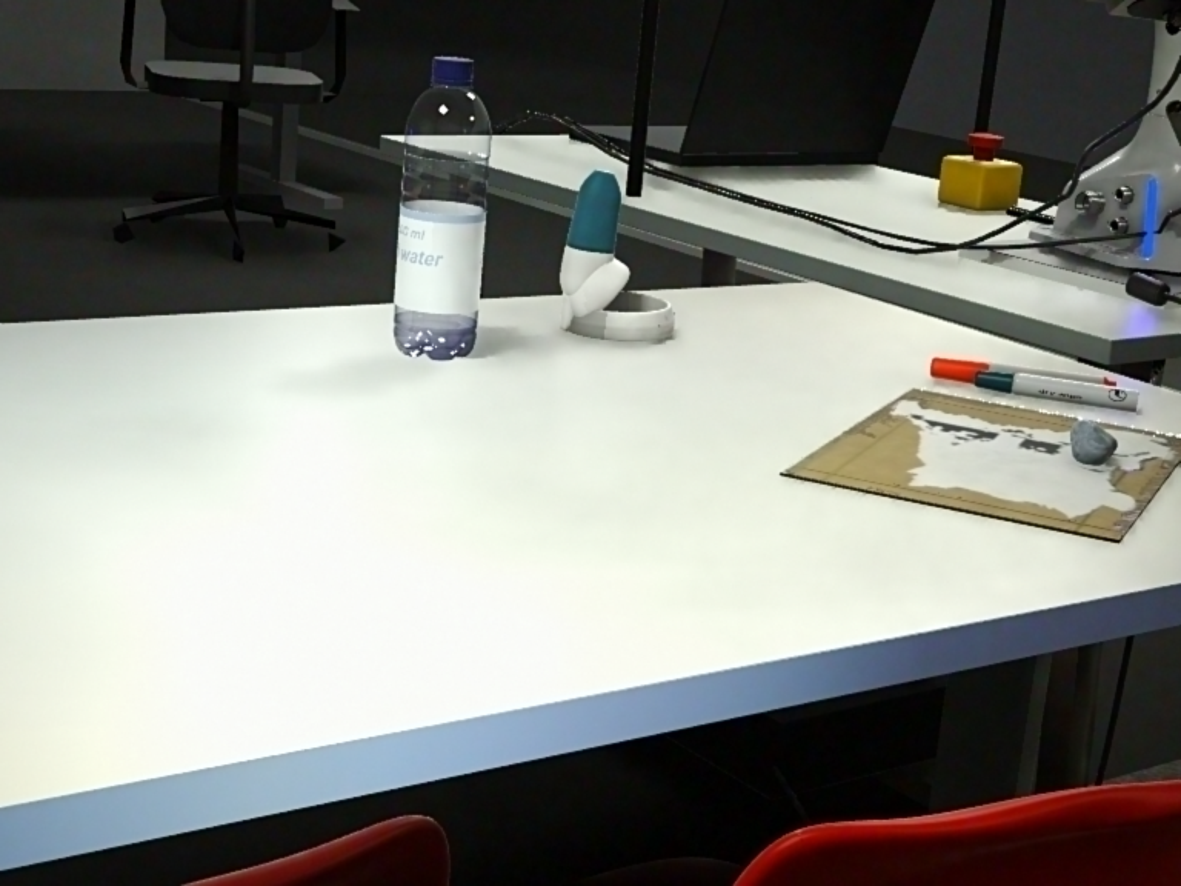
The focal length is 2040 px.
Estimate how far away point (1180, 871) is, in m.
0.845
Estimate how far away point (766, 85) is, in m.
2.526
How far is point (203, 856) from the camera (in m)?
2.272
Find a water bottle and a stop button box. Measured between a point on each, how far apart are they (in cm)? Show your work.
Water bottle: pixel (442, 153), depth ~ 144.2 cm
Stop button box: pixel (974, 179), depth ~ 237.0 cm
Gap across the image ~ 55.9 cm
Depth gap = 237.0 - 144.2 = 92.8 cm
Straight-line distance = sqrt(gap across the image**2 + depth gap**2) = sqrt(55.9**2 + 92.8**2) = 108.3 cm
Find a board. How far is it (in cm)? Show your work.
Position in the image: (918, 463)
Edge pixels: (843, 433), (1157, 490)
Span in pixels = sqrt((1157 - 843)**2 + (490 - 433)**2) = 319 px
True span ~ 20.8 cm
Depth = focal length * true span / span in pixels = 2040 * 20.8 / 319 = 133.0 cm
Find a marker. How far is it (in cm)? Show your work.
Position in the image: (1086, 391)
Edge pixels: (1012, 383), (1137, 401)
Span in pixels = sqrt((1137 - 1012)**2 + (401 - 383)**2) = 126 px
True span ~ 9.3 cm
Depth = focal length * true span / span in pixels = 2040 * 9.3 / 126 = 150.6 cm
